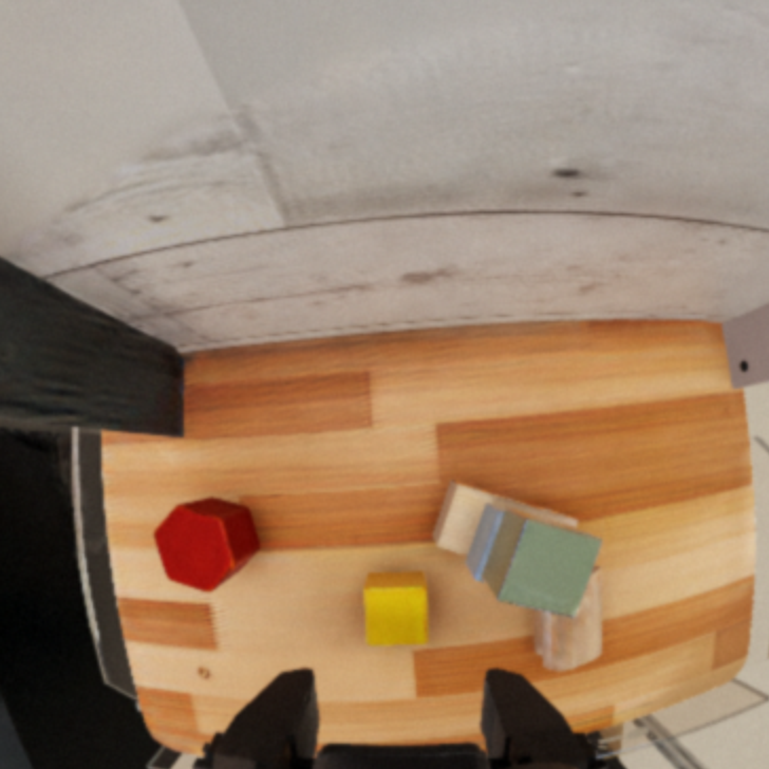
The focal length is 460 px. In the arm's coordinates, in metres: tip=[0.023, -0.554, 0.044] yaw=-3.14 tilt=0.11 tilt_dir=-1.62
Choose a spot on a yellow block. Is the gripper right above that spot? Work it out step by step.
Yellow block: pixel (394, 609)
Where the gripper would land: (400, 623)
Gap right in the picture ≈ -0.003 m
Gap up in the picture ≈ 0.007 m
Picture right, in the arm's axes = (cos(yaw), sin(yaw)) = (cos(-3.14), sin(-3.14)) = (-1.000, -0.002)
Picture up, in the arm's axes = (-sin(yaw), cos(yaw)) = (0.002, -1.000)
Move = gap right · picture right + gap up · picture up = -0.003 · (-1.000, -0.002) + 0.007 · (0.002, -1.000) = (0.003, -0.007) m
New position = tip + move = (0.023, -0.554) + (0.003, -0.007) = (0.026, -0.561) m
Length of the move = √(0.003² + (-0.007)²) = 0.008 m
Lined up (within 0.02 m)? 0.008 < 0.02, so yes
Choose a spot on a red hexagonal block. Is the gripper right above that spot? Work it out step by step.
Red hexagonal block: pixel (222, 535)
Where the gripper would land: (400, 623)
Gap right in the picture ≈ -0.077 m
Gap up in the picture ≈ 0.041 m
Picture right, in the arm's axes = (cos(yaw), sin(yaw)) = (cos(-3.14), sin(-3.14)) = (-1.000, -0.002)
Picture up, in the arm's axes = (-sin(yaw), cos(yaw)) = (0.002, -1.000)
Move = gap right · picture right + gap up · picture up = -0.077 · (-1.000, -0.002) + 0.041 · (0.002, -1.000) = (0.077, -0.041) m
New position = tip + move = (0.023, -0.554) + (0.077, -0.041) = (0.100, -0.595) m
Length of the move = √(0.077² + (-0.041)²) = 0.087 m
Lined up (within 0.02 m)? 0.087 ≥ 0.02, so no
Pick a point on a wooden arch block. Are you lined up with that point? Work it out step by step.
Wooden arch block: pixel (457, 527)
Where the gripper would land: (400, 623)
Gap right in the picture ≈ 0.025 m
Gap up in the picture ≈ 0.046 m
Picture right, in the arm's axes = (cos(yaw), sin(yaw)) = (cos(-3.14), sin(-3.14)) = (-1.000, -0.002)
Picture up, in the arm's axes = (-sin(yaw), cos(yaw)) = (0.002, -1.000)
Move = gap right · picture right + gap up · picture up = 0.025 · (-1.000, -0.002) + 0.046 · (0.002, -1.000) = (-0.025, -0.046) m
New position = tip + move = (0.023, -0.554) + (-0.025, -0.046) = (-0.002, -0.600) m
Length of the move = √((-0.025)² + (-0.046)²) = 0.052 m
Lined up (within 0.02 m)? 0.052 ≥ 0.02, so no
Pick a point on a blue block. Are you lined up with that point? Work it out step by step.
Blue block: pixel (489, 533)
Where the gripper would land: (400, 623)
Gap right in the picture ≈ 0.035 m
Gap up in the picture ≈ 0.047 m
Picture right, in the arm's axes = (cos(yaw), sin(yaw)) = (cos(-3.14), sin(-3.14)) = (-1.000, -0.002)
Picture up, in the arm's axes = (-sin(yaw), cos(yaw)) = (0.002, -1.000)
Move = gap right · picture right + gap up · picture up = 0.035 · (-1.000, -0.002) + 0.047 · (0.002, -1.000) = (-0.035, -0.047) m
New position = tip + move = (0.023, -0.554) + (-0.035, -0.047) = (-0.012, -0.601) m
Length of the move = √((-0.035)² + (-0.047)²) = 0.059 m
Lined up (within 0.02 m)? 0.059 ≥ 0.02, so no
